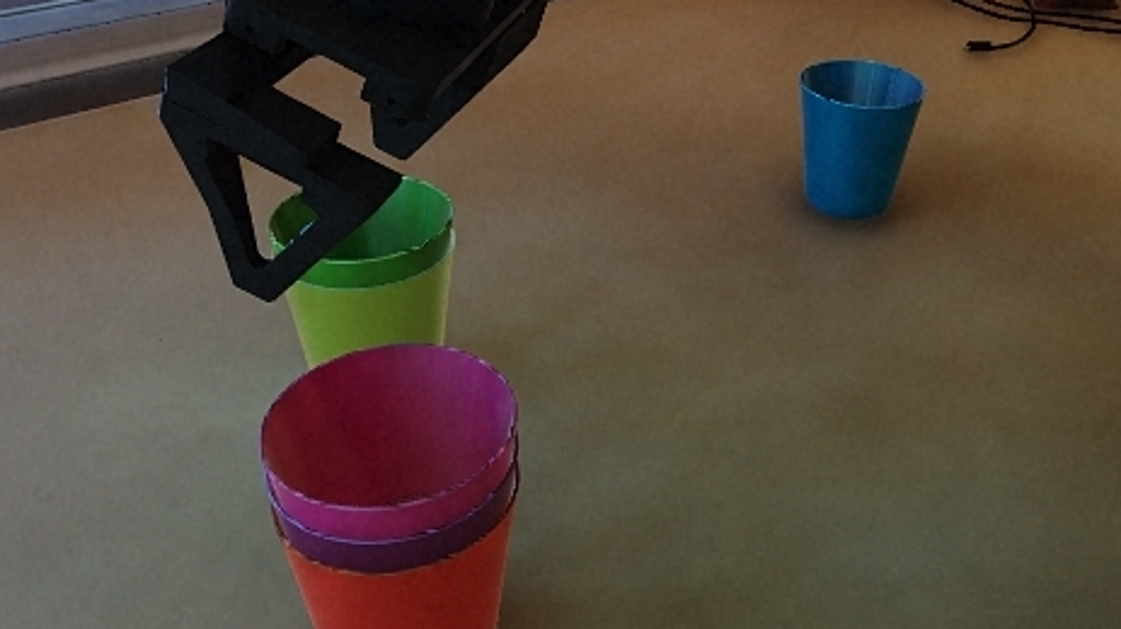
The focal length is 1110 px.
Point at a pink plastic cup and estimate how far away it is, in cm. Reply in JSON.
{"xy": [354, 441], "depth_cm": 38.6}
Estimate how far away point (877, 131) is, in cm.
66.9
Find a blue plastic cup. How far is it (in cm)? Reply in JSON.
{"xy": [880, 122], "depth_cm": 66.5}
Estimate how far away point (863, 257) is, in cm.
66.9
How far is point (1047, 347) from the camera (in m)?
0.596
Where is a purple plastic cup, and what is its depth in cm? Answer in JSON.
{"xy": [415, 552], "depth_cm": 32.8}
